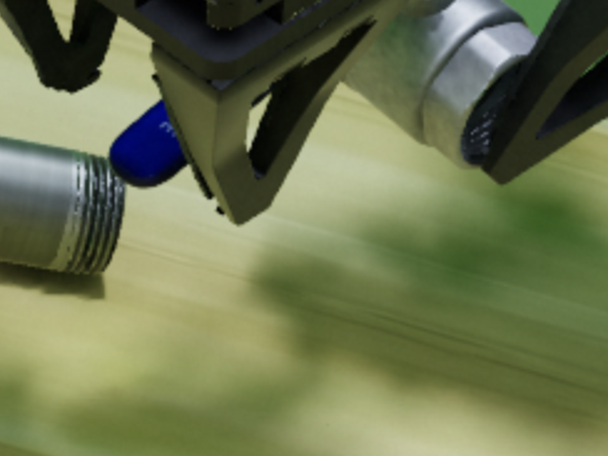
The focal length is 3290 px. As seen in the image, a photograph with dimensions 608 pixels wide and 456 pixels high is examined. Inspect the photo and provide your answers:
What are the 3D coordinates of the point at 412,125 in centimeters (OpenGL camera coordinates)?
(2.8, 2.6, -83.6)

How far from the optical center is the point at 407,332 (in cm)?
89.4

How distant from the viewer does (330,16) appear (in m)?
0.692

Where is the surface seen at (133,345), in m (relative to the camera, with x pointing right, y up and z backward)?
(-0.044, -0.030, -0.840)

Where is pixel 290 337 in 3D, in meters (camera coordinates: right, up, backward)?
(-0.004, -0.029, -0.870)

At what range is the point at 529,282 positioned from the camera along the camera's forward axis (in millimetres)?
948

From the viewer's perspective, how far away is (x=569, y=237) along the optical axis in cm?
98.6

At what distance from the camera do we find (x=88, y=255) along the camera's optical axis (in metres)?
0.851

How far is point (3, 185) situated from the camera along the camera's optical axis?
33.08 inches

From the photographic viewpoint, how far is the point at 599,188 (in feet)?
3.377

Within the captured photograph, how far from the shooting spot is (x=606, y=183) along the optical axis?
103.5 centimetres

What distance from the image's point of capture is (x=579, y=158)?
104.7 cm
